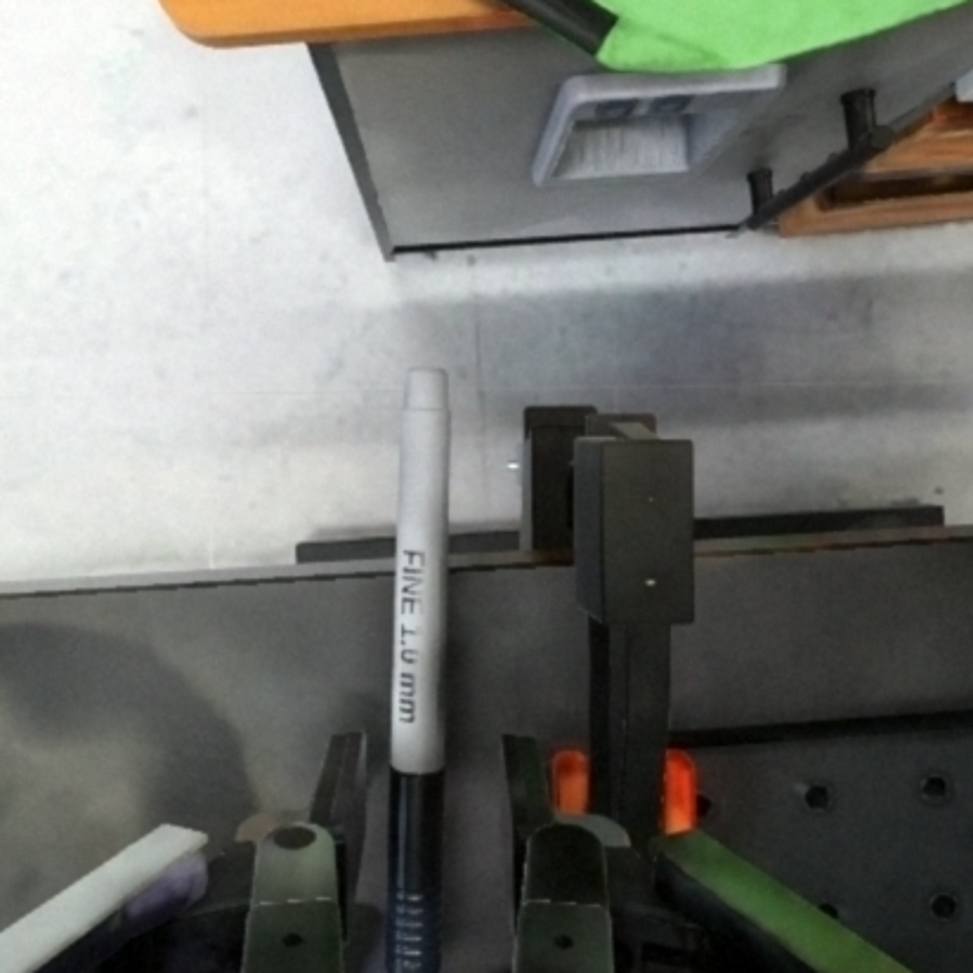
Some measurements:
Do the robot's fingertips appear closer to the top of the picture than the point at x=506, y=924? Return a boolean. True
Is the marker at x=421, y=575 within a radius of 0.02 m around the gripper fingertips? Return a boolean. False
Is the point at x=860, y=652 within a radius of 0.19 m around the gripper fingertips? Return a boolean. True
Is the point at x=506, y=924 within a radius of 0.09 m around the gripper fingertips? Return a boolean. True
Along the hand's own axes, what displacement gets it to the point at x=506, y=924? Right 0.017 m, down 0.043 m, forward 0.019 m
